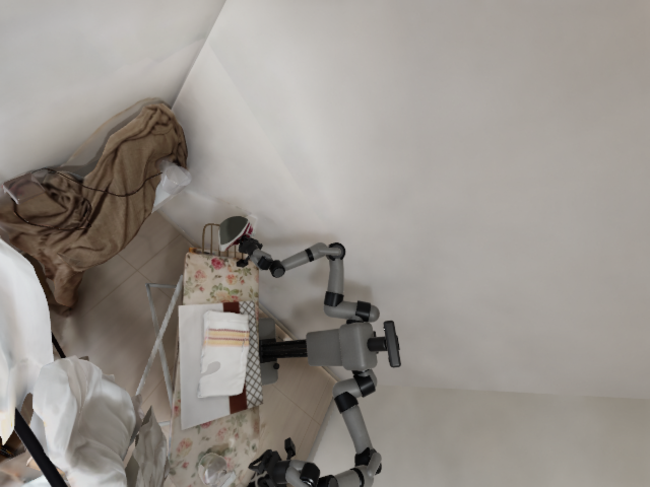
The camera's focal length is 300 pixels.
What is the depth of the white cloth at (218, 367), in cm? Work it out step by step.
Real span ~ 46.2 cm
Edge pixels: (214, 303), (222, 416)
Apparent span = sqrt((222 - 214)**2 + (416 - 303)**2) = 113 px
Depth = focal length * real span / apparent span = 300 * 46.2 / 113 = 122.7 cm
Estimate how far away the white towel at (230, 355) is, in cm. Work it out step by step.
Real span ~ 19.8 cm
Edge pixels: (202, 353), (247, 357)
Apparent span = sqrt((247 - 202)**2 + (357 - 353)**2) = 45 px
Depth = focal length * real span / apparent span = 300 * 19.8 / 45 = 132.0 cm
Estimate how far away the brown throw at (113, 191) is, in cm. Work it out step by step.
Real span ~ 77.0 cm
Edge pixels: (32, 255), (184, 136)
Apparent span = sqrt((184 - 32)**2 + (255 - 136)**2) = 193 px
Depth = focal length * real span / apparent span = 300 * 77.0 / 193 = 119.7 cm
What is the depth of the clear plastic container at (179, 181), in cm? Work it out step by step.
Real span ~ 13.3 cm
Edge pixels: (164, 189), (184, 169)
Apparent span = sqrt((184 - 164)**2 + (189 - 169)**2) = 28 px
Depth = focal length * real span / apparent span = 300 * 13.3 / 28 = 142.5 cm
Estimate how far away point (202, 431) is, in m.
1.177
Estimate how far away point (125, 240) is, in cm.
128.2
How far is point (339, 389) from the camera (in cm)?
126.4
